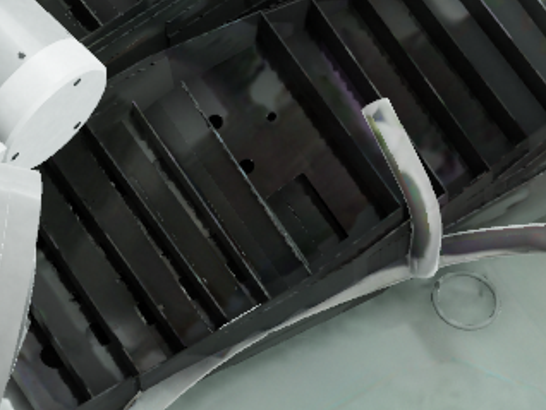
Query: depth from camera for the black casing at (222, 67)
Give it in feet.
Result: 7.1 ft.
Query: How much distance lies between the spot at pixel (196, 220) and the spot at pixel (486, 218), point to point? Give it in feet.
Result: 0.5 ft.
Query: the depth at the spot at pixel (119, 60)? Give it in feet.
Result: 7.1 ft.
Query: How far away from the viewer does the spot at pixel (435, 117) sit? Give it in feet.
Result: 7.1 ft.
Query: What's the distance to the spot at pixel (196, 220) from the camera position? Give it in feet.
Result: 7.1 ft.
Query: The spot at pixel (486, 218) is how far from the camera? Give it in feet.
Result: 7.1 ft.
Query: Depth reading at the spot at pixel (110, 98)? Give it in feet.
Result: 7.1 ft.
